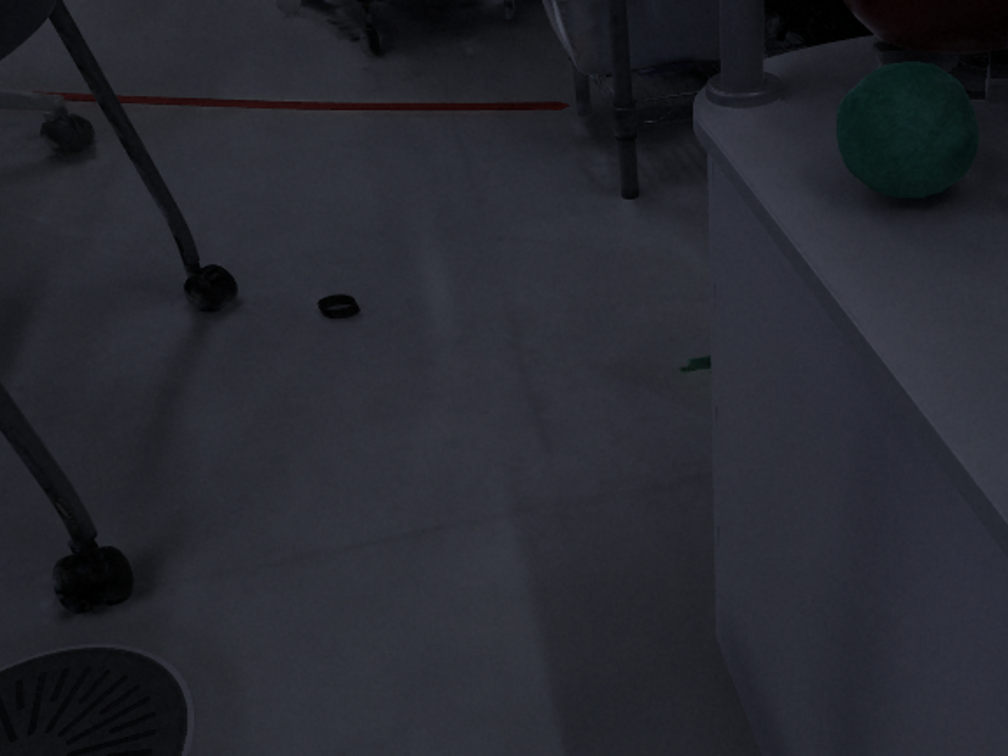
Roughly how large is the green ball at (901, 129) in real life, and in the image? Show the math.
Physical size ≈ 6.2 cm
Opposite edges: (836, 129), (977, 129)
Size in the image = 977 - 836 = 141 px
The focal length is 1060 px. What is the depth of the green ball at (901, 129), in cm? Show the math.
Depth = focal length * physical size / size in the image = 1060 * 6.2 / 141 = 46.6 cm
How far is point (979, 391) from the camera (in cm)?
37.6
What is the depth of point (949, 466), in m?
0.354
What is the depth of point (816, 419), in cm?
50.4
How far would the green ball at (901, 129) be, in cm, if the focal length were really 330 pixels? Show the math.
Depth = focal length * physical size / size in the image = 330 * 6.2 / 141 = 14.5 cm
